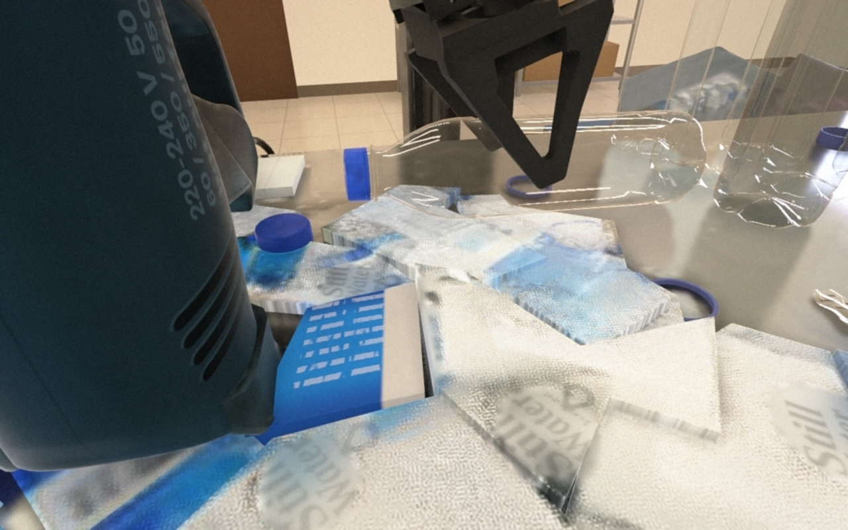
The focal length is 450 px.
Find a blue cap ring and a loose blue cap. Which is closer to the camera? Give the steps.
Blue cap ring: at (693, 288), depth ≈ 20.9 cm
Loose blue cap: at (289, 228), depth ≈ 23.3 cm
Comparison: 20.9 < 23.3
Closer: blue cap ring
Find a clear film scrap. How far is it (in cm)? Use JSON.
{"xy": [838, 305], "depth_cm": 19.6}
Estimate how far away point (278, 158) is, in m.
0.34
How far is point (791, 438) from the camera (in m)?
0.14
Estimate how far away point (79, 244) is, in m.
0.09
